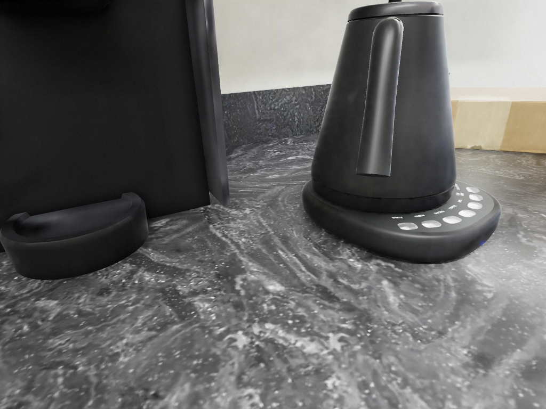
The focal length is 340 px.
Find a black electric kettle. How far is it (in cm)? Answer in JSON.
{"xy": [374, 117], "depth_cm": 22.3}
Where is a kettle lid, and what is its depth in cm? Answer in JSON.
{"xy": [402, 7], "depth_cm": 26.1}
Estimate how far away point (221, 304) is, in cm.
24.4
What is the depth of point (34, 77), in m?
0.29
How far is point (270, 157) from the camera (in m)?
0.58
